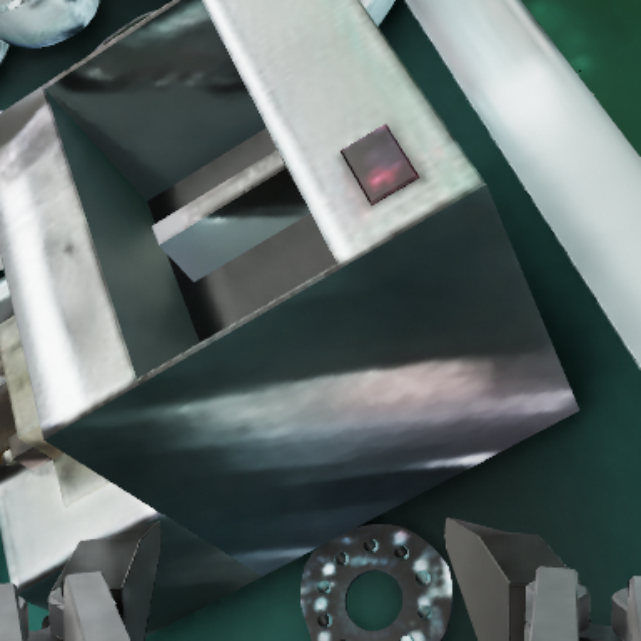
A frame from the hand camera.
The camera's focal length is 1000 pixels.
- up-down alignment to the grey metallic machine seen at column 231, row 206, tool frame: 0.075 meters up
- distance, fingertips to point column 176, row 186: 0.189 meters
- the grey metallic machine seen at column 231, row 206 depth value: 0.310 meters
- gap fingertips point column 299, row 67: 0.134 meters
- left or right from the jaws to the grey metallic machine seen at column 231, row 206: Left
